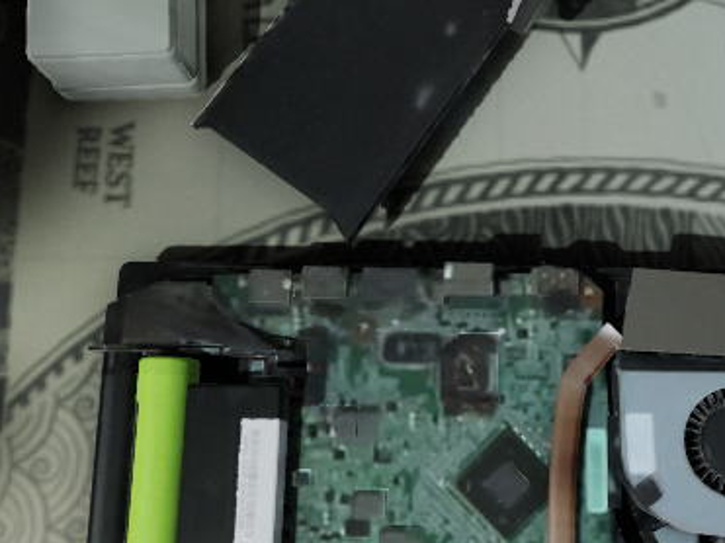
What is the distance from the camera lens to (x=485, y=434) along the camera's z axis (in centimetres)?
28.3

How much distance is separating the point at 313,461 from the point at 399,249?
80 millimetres

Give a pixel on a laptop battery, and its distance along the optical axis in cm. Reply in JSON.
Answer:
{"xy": [213, 483], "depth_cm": 28.4}

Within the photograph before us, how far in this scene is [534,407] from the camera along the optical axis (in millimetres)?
283

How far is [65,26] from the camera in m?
0.314

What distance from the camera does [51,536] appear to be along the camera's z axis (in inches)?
12.38

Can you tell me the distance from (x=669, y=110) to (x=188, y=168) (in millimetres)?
175

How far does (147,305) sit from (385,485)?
0.097 metres

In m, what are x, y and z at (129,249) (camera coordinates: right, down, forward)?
(-0.079, -0.008, 0.332)

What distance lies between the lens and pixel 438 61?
1.019 feet

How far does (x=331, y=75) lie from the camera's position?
31.5 cm

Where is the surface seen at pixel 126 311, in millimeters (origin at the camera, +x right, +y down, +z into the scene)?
(-75, 13, 306)

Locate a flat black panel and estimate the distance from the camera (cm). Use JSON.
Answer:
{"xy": [317, 104], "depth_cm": 31.3}

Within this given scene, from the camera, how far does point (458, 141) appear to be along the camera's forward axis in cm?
32.6

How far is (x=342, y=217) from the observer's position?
0.303 meters
